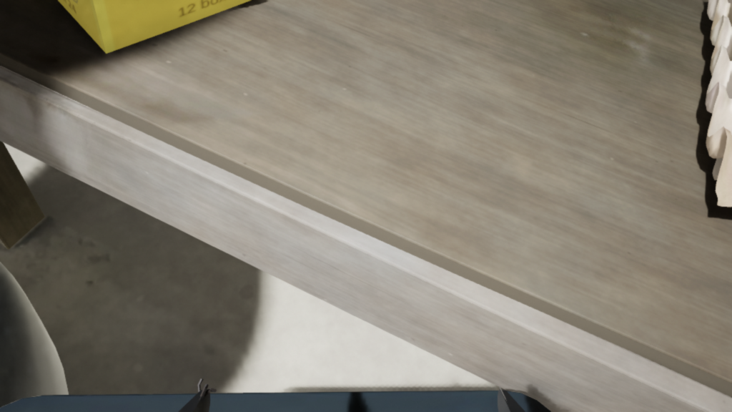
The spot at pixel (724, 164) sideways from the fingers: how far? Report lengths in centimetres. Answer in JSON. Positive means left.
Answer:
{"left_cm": -21.4}
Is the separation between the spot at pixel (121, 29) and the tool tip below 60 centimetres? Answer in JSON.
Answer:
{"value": true}
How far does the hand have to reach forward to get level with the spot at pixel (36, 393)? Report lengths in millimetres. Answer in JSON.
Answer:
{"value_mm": 215}
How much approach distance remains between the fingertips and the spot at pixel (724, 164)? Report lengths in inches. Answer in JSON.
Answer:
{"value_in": 6.3}
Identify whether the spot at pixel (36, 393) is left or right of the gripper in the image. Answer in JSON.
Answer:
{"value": "left"}
